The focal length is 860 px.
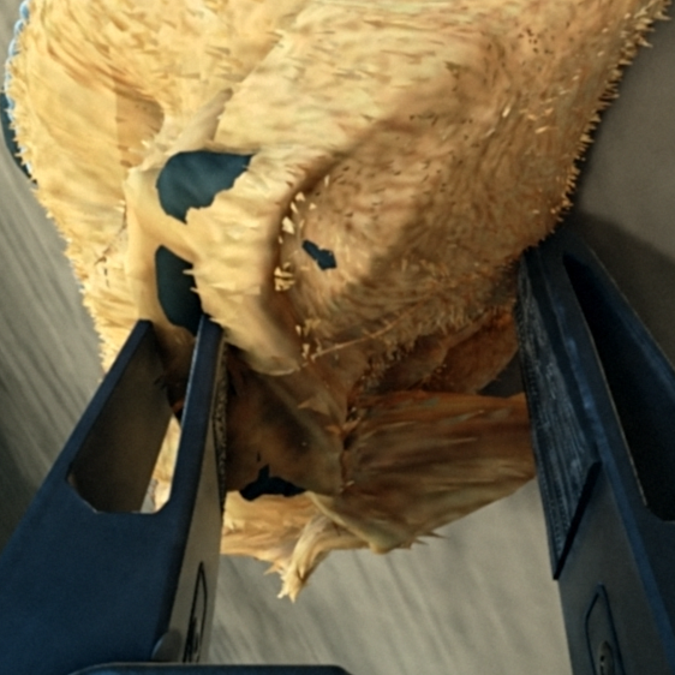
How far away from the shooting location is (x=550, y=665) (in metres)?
0.197

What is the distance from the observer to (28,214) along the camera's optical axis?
0.260 metres

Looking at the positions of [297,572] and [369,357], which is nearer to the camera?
[369,357]

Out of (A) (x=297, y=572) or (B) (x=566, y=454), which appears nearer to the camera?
(B) (x=566, y=454)

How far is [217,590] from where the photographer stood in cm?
31.6

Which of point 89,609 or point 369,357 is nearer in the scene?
point 89,609

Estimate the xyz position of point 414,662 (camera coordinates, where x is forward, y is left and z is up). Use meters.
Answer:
(0.241, -0.021, -0.089)

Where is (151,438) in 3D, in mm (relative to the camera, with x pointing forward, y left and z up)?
(105, 23, -12)

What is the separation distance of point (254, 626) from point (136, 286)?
238 mm

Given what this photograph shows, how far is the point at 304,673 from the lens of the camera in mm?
57

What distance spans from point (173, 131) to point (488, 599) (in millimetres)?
136

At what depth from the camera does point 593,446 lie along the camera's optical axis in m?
0.086

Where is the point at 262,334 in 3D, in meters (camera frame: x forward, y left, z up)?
(0.097, 0.008, 0.000)

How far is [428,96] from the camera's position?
0.288ft

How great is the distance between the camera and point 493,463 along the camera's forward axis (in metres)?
0.129

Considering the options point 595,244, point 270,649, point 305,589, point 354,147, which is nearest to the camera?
point 354,147

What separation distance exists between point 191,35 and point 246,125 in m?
0.018

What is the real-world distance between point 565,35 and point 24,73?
8.2cm

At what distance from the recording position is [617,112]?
0.116 meters

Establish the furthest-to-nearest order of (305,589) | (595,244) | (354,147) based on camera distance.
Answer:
1. (305,589)
2. (595,244)
3. (354,147)

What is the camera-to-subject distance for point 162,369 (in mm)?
106

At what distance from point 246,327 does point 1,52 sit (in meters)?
0.162
